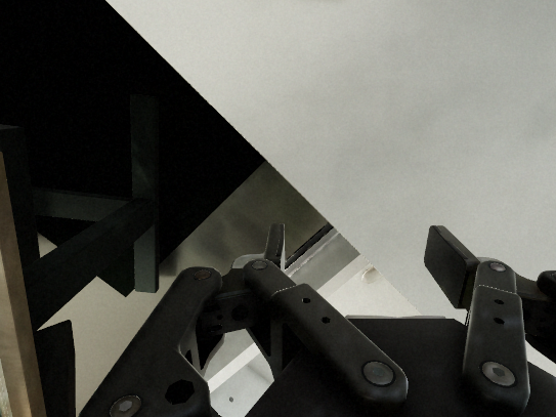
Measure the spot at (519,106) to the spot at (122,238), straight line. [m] 0.899 m
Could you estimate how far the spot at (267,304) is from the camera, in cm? 10.0 cm
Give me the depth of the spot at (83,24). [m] 0.986 m
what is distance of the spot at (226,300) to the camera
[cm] 11.0 cm
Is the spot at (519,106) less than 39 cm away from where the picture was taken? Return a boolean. true
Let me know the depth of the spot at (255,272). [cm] 11.2 cm
